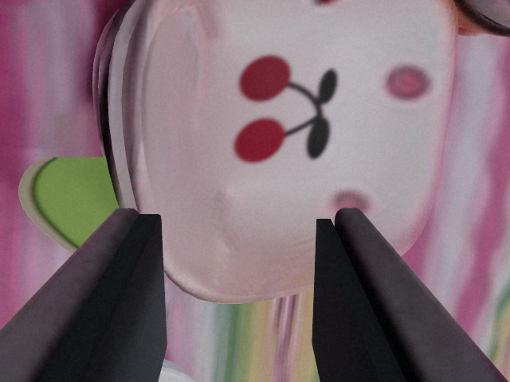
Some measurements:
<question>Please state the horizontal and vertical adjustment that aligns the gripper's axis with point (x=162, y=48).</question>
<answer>Left 2.2 cm, up 3.2 cm.</answer>
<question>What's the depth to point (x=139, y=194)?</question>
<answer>~13.6 cm.</answer>
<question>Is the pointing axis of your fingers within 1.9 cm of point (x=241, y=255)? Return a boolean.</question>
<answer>False</answer>
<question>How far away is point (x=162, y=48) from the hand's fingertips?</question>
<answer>~9.1 cm.</answer>
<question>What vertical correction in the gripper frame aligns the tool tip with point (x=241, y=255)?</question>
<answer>Down 3.5 cm.</answer>
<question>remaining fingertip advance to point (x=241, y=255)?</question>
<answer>~9.3 cm.</answer>
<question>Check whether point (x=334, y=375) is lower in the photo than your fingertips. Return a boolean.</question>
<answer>True.</answer>
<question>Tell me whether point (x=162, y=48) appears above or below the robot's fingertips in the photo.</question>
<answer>Above.</answer>
